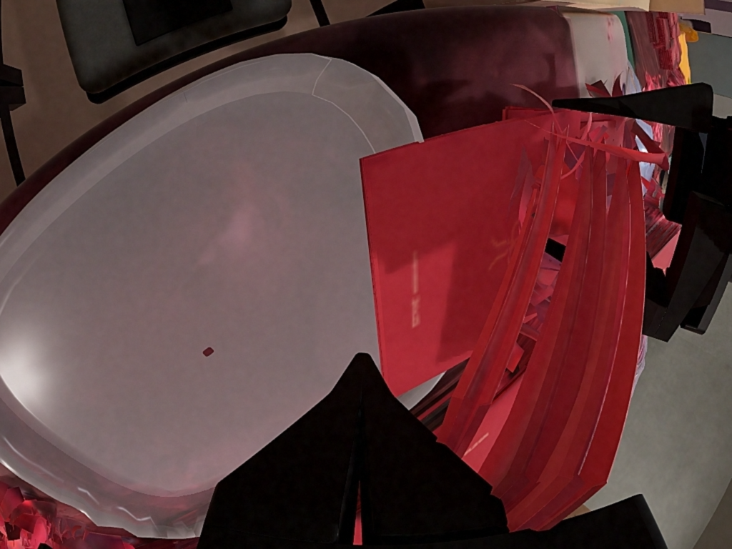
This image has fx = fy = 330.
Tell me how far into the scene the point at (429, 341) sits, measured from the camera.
177 mm
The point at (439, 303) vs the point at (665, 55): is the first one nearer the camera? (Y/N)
Y
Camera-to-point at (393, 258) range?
145 mm
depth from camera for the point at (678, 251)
105 mm
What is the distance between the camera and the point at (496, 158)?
145 mm
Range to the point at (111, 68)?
404 mm
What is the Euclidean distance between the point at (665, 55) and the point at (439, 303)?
1794 mm
